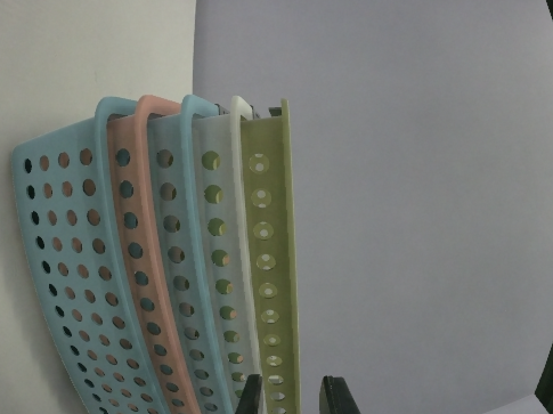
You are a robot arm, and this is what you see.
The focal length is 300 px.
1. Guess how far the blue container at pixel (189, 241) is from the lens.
~132 mm
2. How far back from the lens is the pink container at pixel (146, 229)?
~125 mm
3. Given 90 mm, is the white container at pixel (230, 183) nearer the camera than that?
No
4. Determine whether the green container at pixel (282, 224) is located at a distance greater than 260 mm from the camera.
No
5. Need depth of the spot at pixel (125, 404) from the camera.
~156 mm
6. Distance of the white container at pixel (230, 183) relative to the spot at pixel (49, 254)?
~117 mm
